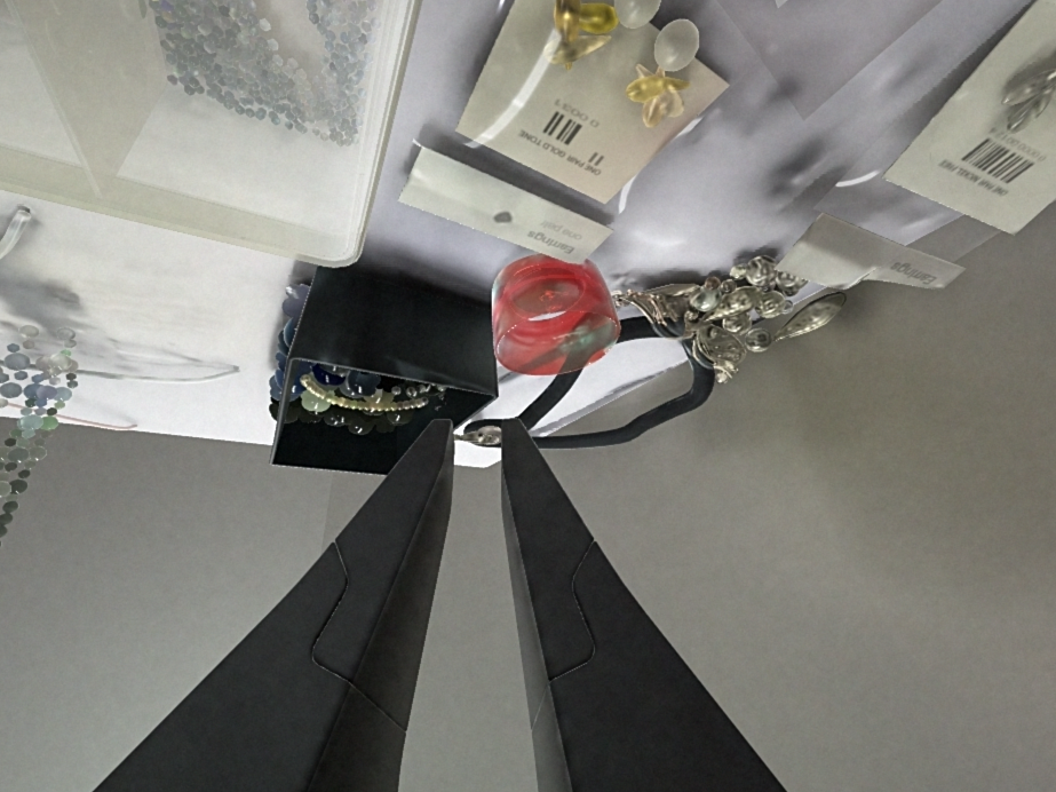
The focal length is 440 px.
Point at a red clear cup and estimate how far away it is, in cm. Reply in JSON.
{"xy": [530, 275], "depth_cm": 14.2}
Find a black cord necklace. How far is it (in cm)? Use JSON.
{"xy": [711, 345], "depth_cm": 18.4}
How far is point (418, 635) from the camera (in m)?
0.072
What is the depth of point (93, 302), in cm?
16.7
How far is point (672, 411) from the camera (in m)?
0.218
